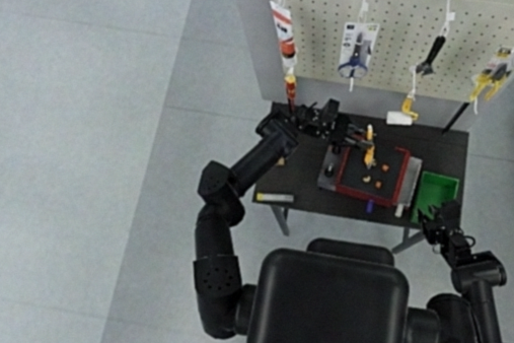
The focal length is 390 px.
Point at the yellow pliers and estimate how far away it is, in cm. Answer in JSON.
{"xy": [505, 62], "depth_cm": 88.5}
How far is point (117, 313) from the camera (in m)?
2.189
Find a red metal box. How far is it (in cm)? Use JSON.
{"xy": [328, 179], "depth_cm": 132.5}
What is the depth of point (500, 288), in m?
2.197
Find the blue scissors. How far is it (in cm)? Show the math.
Pixel: (353, 53)
Edges: (342, 38), (373, 46)
Span in pixels = sqrt((373 - 342)**2 + (46 - 38)**2) = 32 px
True span ~ 7.9 cm
Distance = focal length * true span / span in pixels = 390 * 7.9 / 32 = 96.3 cm
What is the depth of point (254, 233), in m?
2.269
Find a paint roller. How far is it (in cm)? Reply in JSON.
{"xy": [392, 116], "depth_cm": 122.5}
